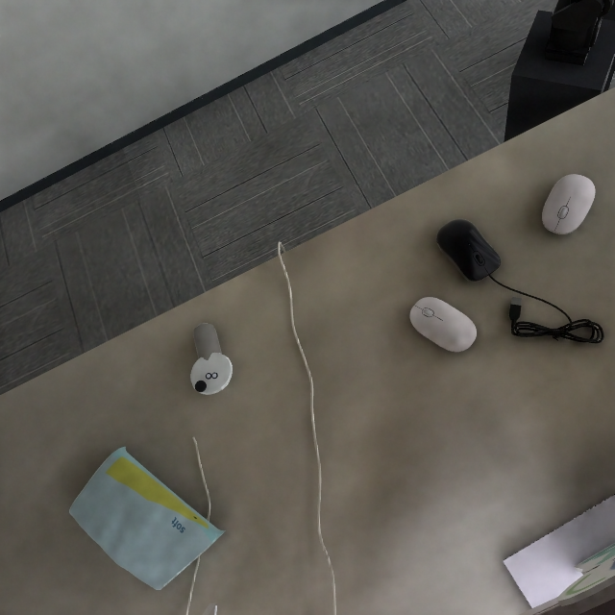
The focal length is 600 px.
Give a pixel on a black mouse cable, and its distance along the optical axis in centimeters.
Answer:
[556, 333], 80.4 centimeters

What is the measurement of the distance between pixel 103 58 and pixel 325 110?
2.315 feet

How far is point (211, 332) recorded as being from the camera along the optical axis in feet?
2.98

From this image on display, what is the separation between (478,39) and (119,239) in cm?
134.5

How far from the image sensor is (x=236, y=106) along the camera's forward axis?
2075mm

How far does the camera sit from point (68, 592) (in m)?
0.85

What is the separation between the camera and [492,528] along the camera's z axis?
751mm

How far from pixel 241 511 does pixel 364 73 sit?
1607 mm

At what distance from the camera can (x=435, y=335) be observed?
32.79 inches

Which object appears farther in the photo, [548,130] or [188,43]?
[188,43]

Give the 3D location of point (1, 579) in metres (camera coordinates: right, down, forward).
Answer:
(-0.449, 0.399, 0.875)

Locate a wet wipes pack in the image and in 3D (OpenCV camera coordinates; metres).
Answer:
(139,509), at (-0.222, 0.268, 0.790)

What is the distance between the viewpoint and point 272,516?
819 mm

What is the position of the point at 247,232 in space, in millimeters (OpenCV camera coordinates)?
(-189, -238, 1881)

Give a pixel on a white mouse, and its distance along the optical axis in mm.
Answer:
[578,202], 846 mm

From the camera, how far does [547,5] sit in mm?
1927

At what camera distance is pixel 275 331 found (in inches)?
36.08

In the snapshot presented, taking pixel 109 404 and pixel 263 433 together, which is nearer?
pixel 263 433

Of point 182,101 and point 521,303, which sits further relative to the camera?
point 182,101

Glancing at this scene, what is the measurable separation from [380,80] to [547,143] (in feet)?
3.83
